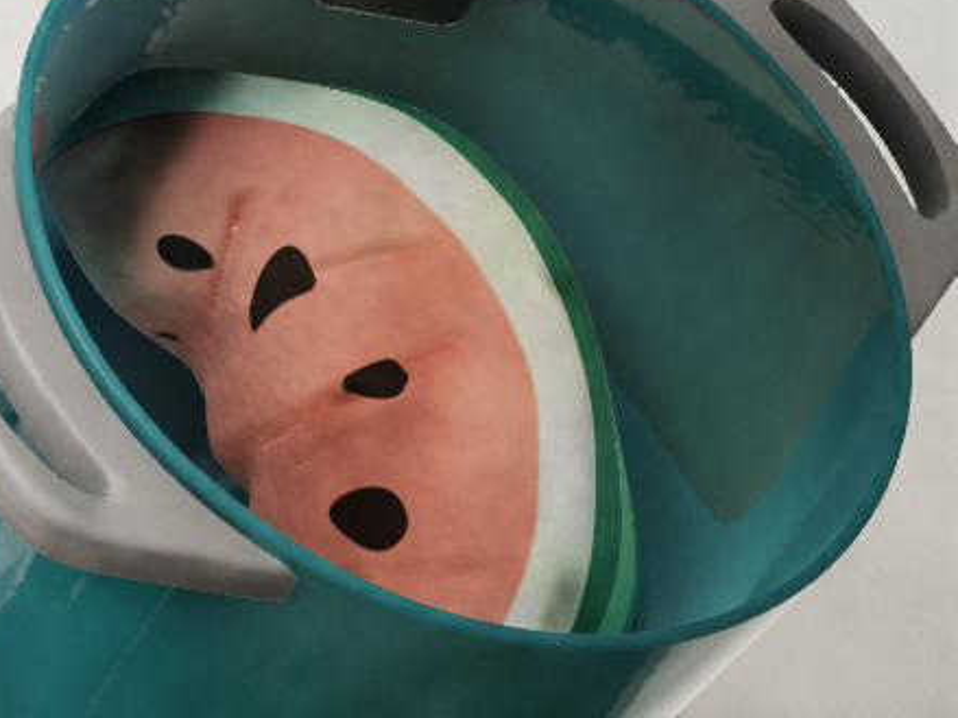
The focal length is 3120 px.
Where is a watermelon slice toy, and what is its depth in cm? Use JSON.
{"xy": [361, 254], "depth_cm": 40.0}
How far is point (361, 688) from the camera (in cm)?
34.3
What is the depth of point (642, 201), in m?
0.423
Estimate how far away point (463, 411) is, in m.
0.388
